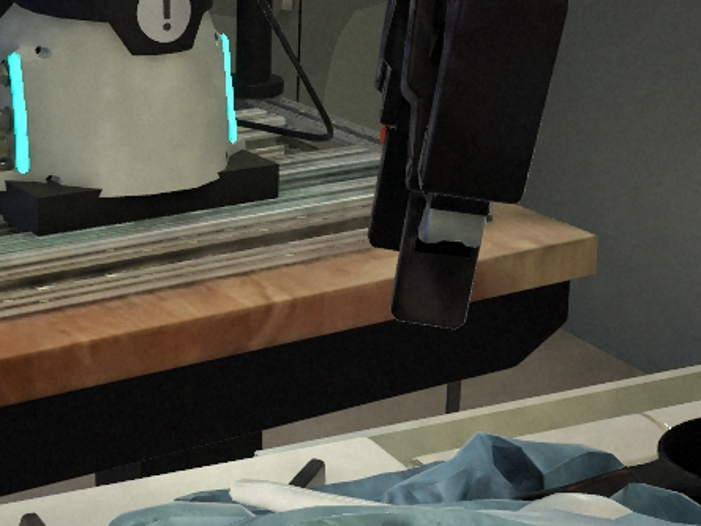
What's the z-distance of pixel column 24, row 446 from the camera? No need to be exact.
about 98 cm
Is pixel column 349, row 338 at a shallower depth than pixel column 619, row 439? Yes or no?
no
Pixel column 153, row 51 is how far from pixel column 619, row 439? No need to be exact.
about 41 cm
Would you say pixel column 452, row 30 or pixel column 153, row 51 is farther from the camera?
pixel column 153, row 51
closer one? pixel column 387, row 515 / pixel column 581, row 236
pixel column 387, row 515
